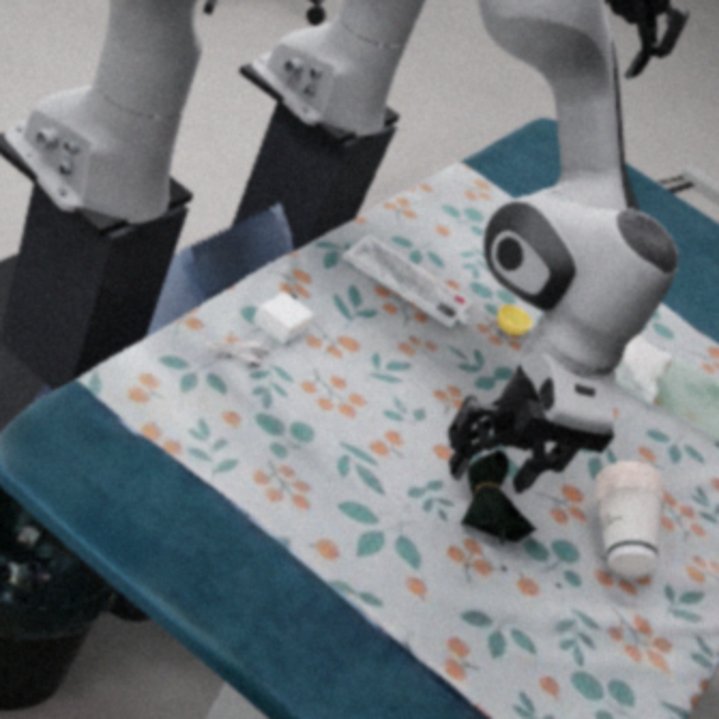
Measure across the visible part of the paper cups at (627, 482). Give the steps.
Physical size ≈ 7.1 cm
Edge pixels: (597, 483), (663, 481)
Size in the image = sqrt((663 - 597)^2 + (483 - 481)^2) = 66 px
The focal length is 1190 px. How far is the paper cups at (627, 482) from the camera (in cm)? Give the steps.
Distance from the camera = focal length * physical size / size in the image = 1190 * 7.1 / 66 = 128.0 cm
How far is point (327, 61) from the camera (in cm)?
174.5
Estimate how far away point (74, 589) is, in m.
1.713
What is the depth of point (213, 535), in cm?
116.2
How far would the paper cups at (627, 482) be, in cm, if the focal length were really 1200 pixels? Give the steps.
Distance from the camera = focal length * physical size / size in the image = 1200 * 7.1 / 66 = 129.1 cm
